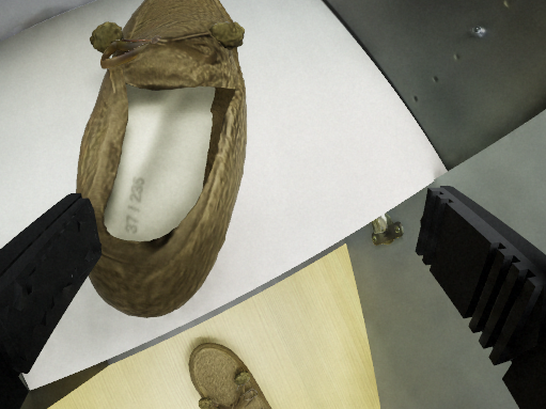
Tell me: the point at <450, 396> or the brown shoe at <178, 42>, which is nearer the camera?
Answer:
Closer: the brown shoe at <178, 42>
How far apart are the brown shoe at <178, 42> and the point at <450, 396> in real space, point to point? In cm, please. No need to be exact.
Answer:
Somewhere around 37 centimetres.
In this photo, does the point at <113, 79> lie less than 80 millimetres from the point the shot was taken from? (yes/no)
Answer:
No
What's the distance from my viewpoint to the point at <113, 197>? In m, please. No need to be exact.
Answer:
The depth is 0.17 metres.
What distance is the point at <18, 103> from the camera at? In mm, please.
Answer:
The depth is 210 millimetres.
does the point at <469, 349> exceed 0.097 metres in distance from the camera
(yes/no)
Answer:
Yes
